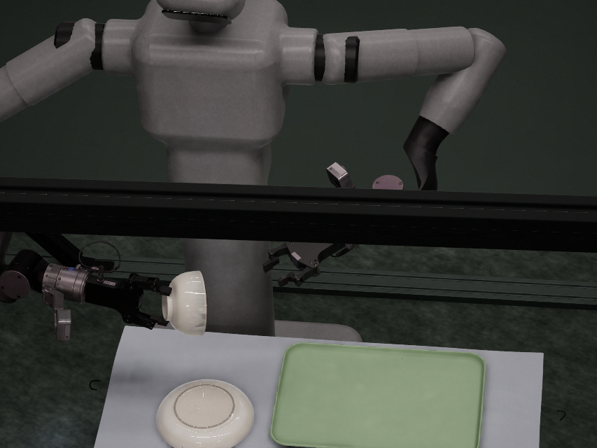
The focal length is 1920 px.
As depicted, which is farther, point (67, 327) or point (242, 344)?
point (242, 344)

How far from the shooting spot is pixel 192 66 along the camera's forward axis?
10.938 ft

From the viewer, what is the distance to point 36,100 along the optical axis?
3.447 meters

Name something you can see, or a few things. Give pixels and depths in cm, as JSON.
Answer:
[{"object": "small white bowl", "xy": [185, 292], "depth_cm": 329.1}, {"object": "white plate", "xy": [226, 409], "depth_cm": 347.0}]

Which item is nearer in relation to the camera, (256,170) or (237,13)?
(237,13)

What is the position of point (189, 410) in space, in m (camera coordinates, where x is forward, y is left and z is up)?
(3.472, 0.197, -0.337)

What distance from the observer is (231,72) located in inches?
131.13

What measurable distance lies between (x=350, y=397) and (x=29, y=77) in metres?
0.822

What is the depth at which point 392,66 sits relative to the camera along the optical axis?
3403 millimetres

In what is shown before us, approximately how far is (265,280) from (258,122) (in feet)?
1.466

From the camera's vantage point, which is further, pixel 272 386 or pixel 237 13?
pixel 272 386

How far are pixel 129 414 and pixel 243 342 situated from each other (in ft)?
0.894

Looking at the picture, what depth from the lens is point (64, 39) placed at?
3405 mm

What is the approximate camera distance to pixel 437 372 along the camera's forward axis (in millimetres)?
3560

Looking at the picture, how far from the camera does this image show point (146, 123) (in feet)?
11.288

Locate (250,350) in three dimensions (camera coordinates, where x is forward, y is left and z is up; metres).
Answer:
(3.626, 0.091, -0.238)

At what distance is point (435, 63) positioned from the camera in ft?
11.318

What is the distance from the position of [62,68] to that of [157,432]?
67.7 centimetres
